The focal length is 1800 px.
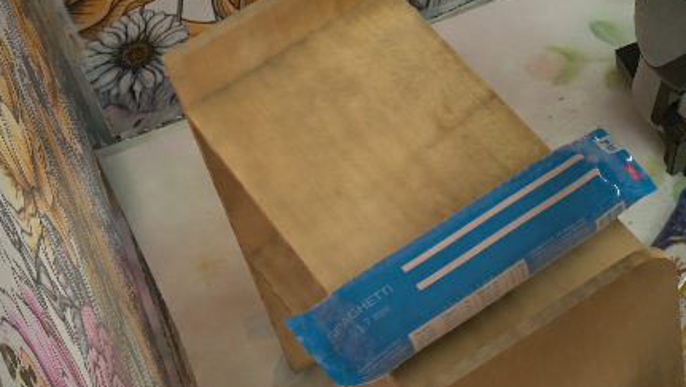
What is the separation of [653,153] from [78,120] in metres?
0.637

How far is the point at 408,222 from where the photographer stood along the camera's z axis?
4.428 ft

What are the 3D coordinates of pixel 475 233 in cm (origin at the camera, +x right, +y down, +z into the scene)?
(9.4, 2.8, 128.8)

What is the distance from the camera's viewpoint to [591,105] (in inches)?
75.94

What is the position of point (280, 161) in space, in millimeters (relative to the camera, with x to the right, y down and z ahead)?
(-49, -25, 1410)

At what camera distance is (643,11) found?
129.3 cm

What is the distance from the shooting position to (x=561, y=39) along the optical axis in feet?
6.539

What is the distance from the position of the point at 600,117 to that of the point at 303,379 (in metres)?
0.431

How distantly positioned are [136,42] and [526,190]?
81.5 cm

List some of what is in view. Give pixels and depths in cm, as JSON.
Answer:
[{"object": "blue pasta packet", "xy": [425, 282], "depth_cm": 127.3}]

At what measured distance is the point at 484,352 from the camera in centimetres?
120.6

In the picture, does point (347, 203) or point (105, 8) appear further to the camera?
point (105, 8)

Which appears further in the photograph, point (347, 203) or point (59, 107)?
point (59, 107)

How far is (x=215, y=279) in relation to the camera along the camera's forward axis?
188.7 cm

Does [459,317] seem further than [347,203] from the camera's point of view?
No

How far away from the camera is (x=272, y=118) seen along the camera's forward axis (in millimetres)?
1438

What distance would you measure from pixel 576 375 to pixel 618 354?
3.6 cm

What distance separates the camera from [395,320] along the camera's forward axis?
4.136 ft
